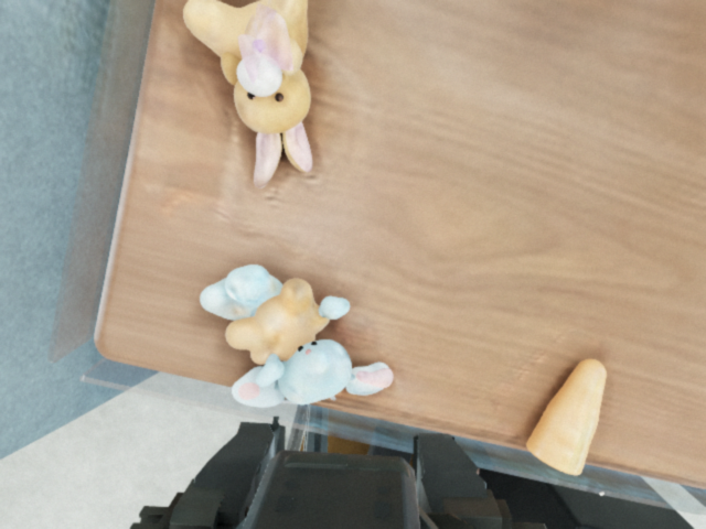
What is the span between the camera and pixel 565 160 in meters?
0.276

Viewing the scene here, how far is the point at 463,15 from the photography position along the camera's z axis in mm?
262

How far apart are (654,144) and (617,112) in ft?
0.088

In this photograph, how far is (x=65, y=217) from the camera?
275 millimetres

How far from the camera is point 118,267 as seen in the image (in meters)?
0.275

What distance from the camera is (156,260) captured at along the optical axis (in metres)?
0.275

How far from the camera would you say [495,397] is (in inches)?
11.62

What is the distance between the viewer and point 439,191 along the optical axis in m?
0.276

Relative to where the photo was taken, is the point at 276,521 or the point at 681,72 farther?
the point at 681,72

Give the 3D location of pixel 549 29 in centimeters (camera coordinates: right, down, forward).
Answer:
(9.9, -11.9, 26.5)

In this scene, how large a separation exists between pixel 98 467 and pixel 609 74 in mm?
1053

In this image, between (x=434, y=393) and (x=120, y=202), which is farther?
(x=434, y=393)

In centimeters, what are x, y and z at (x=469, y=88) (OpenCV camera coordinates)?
(5.9, -9.0, 26.8)

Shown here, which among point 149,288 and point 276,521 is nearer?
point 276,521

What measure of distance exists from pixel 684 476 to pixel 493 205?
199mm

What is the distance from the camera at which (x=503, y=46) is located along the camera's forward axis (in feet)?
0.871

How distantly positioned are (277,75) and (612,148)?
177mm
